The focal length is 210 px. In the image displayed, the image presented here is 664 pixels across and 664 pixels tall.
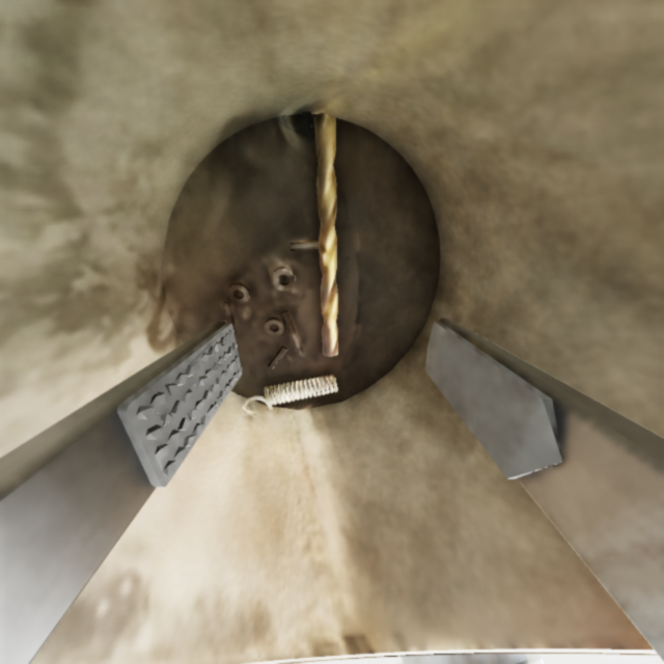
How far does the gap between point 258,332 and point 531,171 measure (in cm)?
13.6

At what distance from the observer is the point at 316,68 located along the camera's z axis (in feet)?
0.230

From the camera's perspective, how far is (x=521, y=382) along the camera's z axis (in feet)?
0.159

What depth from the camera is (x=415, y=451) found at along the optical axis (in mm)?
119

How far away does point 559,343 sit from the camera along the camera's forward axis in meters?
0.077

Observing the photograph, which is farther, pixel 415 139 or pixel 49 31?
pixel 415 139

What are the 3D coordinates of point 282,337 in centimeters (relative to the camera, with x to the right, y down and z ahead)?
(-3.2, 0.4, 14.0)

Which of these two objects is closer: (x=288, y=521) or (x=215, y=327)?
(x=215, y=327)

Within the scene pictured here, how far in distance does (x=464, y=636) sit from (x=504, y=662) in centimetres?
34.1

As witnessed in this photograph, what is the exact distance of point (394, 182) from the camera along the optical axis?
0.127 m

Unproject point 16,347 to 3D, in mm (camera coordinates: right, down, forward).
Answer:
(-89, 4, 60)

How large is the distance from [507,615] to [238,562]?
10.0cm

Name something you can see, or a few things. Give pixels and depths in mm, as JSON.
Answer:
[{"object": "tension spring", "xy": [312, 385], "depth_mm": 140}]

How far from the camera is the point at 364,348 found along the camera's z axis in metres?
0.155

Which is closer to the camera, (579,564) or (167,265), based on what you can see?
(579,564)

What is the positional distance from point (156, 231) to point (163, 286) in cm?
2.8

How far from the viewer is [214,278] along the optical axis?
12.0 centimetres

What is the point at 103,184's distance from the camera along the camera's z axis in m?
0.067
